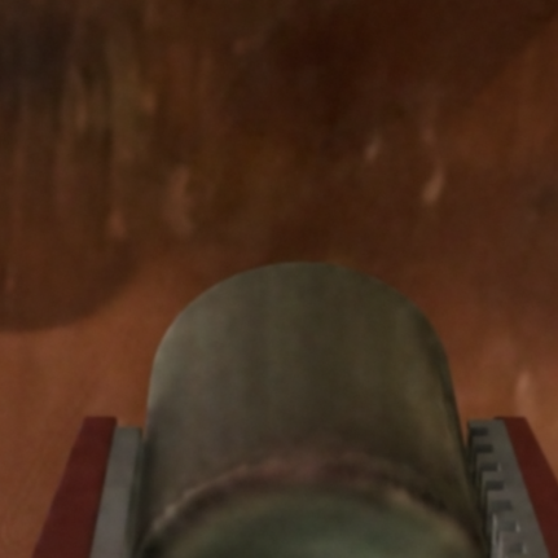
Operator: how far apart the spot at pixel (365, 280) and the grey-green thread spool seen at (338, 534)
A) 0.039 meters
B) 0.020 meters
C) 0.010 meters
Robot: A) 0.039 meters
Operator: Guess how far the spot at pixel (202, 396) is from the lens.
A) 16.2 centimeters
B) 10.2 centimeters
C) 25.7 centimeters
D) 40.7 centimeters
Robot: A) 16.2 centimeters
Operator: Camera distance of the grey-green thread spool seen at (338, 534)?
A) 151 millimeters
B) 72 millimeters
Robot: A) 151 millimeters
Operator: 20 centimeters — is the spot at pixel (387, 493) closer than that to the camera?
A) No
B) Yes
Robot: B) Yes
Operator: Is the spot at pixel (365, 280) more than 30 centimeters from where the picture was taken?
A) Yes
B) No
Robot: B) No
